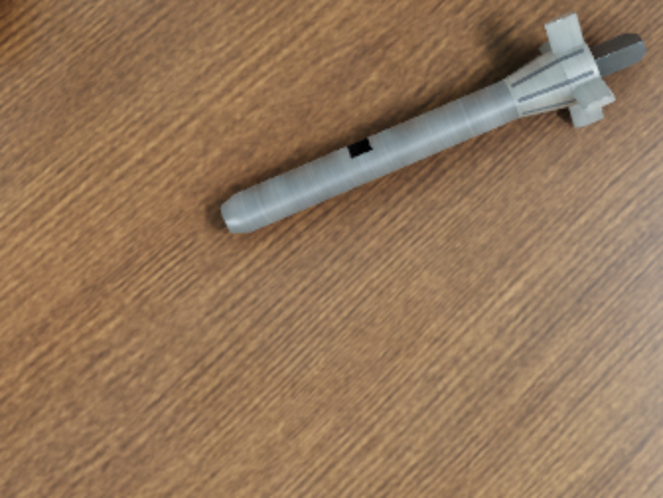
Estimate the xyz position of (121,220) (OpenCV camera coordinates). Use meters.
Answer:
(-0.061, -0.009, 0.316)

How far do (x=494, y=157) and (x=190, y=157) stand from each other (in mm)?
91

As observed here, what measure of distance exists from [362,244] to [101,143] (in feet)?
0.27

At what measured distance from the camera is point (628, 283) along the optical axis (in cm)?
30.5

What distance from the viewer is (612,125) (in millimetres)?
310

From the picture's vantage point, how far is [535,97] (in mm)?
292

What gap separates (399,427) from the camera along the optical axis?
1.002 feet

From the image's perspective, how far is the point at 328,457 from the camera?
306 millimetres

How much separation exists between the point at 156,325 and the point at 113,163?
50 mm

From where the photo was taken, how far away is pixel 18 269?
317 mm

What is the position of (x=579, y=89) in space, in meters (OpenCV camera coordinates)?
(0.070, -0.045, 0.288)

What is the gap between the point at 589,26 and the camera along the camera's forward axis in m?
0.31

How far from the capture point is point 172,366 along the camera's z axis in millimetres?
311

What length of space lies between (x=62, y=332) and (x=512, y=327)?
131 millimetres

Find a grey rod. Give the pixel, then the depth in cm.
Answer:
[340,172], 29.9 cm
